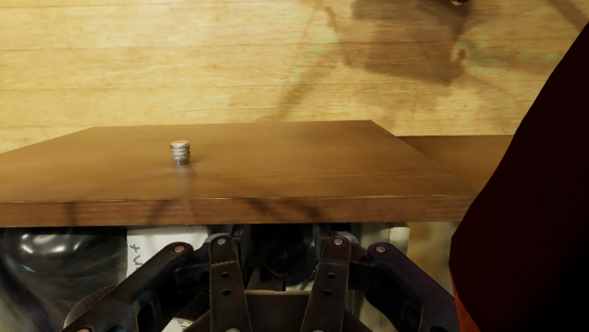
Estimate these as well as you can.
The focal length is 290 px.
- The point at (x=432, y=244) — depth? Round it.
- Approximately 31 cm.
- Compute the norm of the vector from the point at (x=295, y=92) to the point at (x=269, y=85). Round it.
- Approximately 10 cm.
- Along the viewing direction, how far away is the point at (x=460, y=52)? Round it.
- Approximately 103 cm.
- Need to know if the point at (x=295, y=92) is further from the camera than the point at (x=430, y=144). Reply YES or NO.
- YES.
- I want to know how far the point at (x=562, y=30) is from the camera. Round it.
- Approximately 101 cm.
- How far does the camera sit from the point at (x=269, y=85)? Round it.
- Approximately 105 cm.
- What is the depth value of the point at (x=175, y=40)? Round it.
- Approximately 100 cm.
